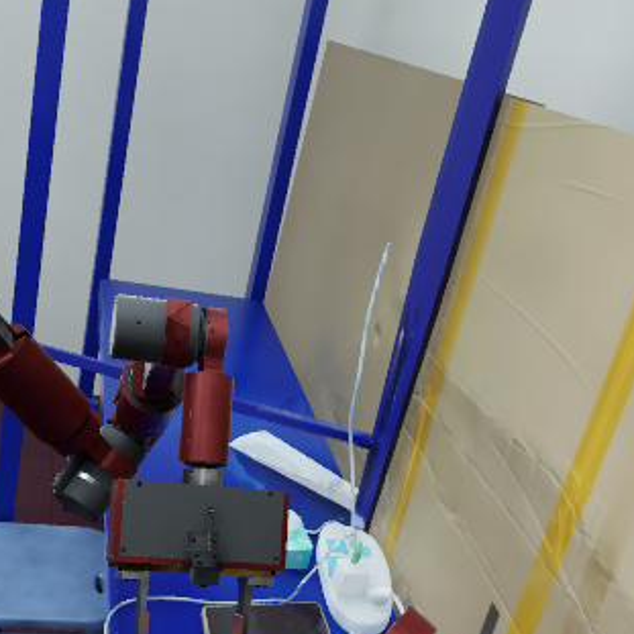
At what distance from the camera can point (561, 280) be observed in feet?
3.331

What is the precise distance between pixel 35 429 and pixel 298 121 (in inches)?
61.54

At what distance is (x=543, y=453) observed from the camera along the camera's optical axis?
989 millimetres

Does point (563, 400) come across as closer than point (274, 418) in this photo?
Yes

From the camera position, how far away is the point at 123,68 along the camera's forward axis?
2.264 m

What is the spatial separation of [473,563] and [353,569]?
0.181 meters

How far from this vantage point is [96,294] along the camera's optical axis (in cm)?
242.5

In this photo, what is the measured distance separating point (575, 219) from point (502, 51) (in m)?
0.297

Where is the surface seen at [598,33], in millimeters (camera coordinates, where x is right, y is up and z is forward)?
(451, 449, 1570)

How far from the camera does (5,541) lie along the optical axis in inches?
64.52

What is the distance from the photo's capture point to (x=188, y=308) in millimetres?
844

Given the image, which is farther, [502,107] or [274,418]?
[274,418]

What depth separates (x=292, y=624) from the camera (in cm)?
114.6

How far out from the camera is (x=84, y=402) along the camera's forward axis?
3.377ft

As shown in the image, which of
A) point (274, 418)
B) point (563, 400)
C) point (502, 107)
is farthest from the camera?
point (274, 418)

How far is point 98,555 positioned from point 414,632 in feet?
4.444

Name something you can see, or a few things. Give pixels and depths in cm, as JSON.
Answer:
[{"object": "phone", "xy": [304, 626], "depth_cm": 114.8}, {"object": "long white slab", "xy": [296, 469], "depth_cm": 152.4}, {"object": "light blue stool", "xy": [31, 571], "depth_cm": 156.9}]

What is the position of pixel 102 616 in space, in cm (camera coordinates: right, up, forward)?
(-36.6, -51.0, 149.7)
